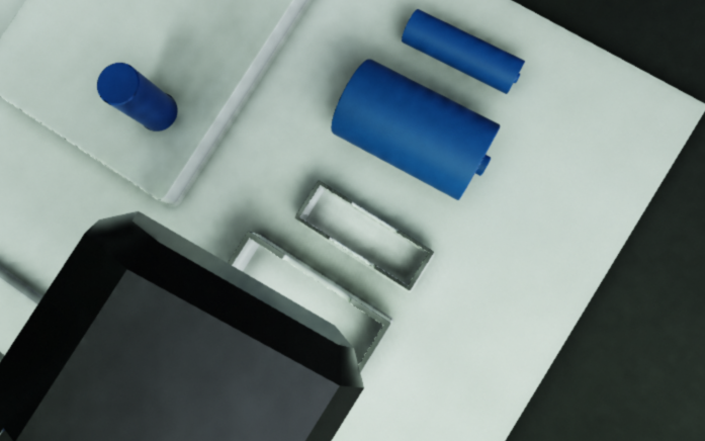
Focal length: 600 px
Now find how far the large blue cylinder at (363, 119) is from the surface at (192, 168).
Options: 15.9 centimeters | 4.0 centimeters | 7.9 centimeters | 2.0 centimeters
7.9 centimeters
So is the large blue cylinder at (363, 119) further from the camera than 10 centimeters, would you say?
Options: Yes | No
Yes
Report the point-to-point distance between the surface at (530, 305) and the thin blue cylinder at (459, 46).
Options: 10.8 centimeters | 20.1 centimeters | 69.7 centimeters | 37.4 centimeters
10.8 centimeters
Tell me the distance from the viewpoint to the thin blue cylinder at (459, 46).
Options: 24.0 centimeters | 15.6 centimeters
24.0 centimeters
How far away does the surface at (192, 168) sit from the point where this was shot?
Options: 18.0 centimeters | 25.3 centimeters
25.3 centimeters
